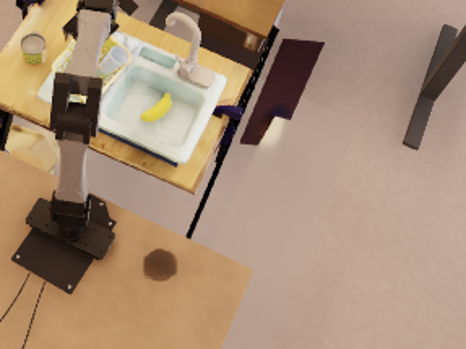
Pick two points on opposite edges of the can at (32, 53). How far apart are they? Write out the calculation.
Physical size ≈ 8.4 cm
Edges: (32, 32), (32, 66)
Size in the image = 66 - 32 = 34 px
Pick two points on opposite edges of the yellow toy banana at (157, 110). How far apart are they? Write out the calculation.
Physical size ≈ 8.2 cm
Edges: (145, 121), (170, 100)
Size in the image = sqrt((170 - 145)^2 + (121 - 100)^2) = 33 px
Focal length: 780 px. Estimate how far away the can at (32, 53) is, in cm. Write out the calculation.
Depth = focal length * physical size / size in the image = 780 * 8.4 / 34 = 192.7 cm
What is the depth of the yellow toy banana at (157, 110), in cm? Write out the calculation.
Depth = focal length * physical size / size in the image = 780 * 8.2 / 33 = 193.8 cm
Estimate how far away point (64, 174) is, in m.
1.590
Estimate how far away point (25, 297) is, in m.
1.715
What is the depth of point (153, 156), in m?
1.867
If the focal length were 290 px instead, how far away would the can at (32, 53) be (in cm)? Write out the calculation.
Depth = focal length * physical size / size in the image = 290 * 8.4 / 34 = 71.6 cm
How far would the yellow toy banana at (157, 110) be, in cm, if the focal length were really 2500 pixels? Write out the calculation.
Depth = focal length * physical size / size in the image = 2500 * 8.2 / 33 = 621.2 cm
